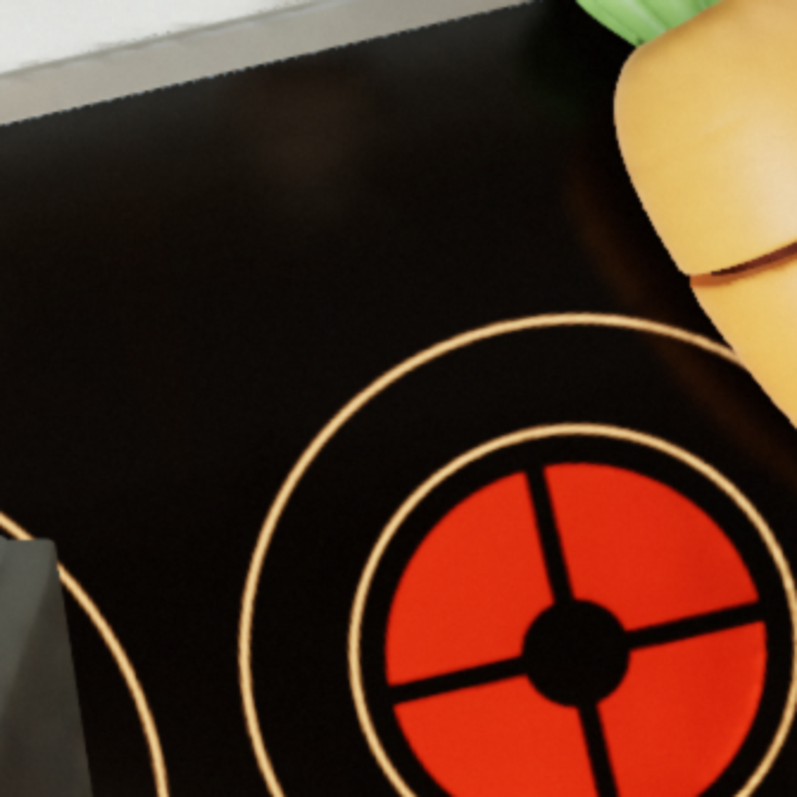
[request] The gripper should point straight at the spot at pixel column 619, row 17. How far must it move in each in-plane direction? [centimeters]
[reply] right by 2.0 cm, up by 1.7 cm
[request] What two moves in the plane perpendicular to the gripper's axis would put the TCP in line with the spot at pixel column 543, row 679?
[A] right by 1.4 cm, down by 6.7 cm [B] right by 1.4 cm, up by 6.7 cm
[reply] [A] right by 1.4 cm, down by 6.7 cm
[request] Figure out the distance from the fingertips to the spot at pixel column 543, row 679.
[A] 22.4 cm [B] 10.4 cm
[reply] [B] 10.4 cm
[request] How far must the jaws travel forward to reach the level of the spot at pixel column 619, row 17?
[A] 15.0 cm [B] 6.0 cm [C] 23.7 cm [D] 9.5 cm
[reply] [D] 9.5 cm
